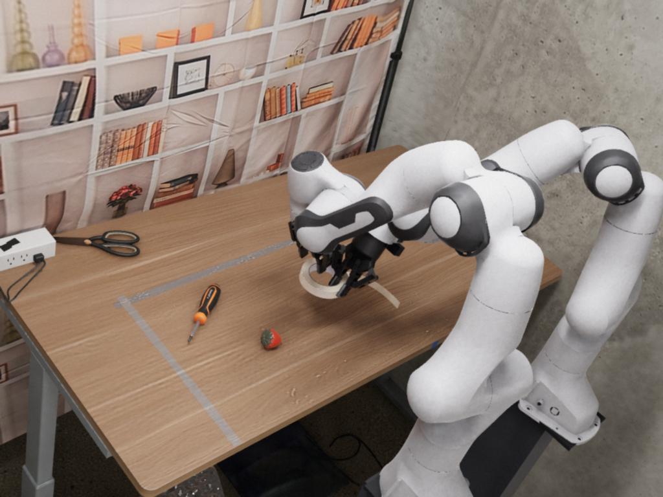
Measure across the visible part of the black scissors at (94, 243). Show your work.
Real size ~ 16.9 cm
Edges: (62, 243), (133, 243)
Apparent size = 133 - 62 = 71 px
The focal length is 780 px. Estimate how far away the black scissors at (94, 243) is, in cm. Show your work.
Distance from the camera = focal length * real size / apparent size = 780 * 16.9 / 71 = 185.7 cm
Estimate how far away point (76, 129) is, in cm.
171.4
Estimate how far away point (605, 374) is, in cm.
239.3
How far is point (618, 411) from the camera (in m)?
2.394
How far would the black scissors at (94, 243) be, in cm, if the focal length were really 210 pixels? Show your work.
Distance from the camera = focal length * real size / apparent size = 210 * 16.9 / 71 = 50.0 cm
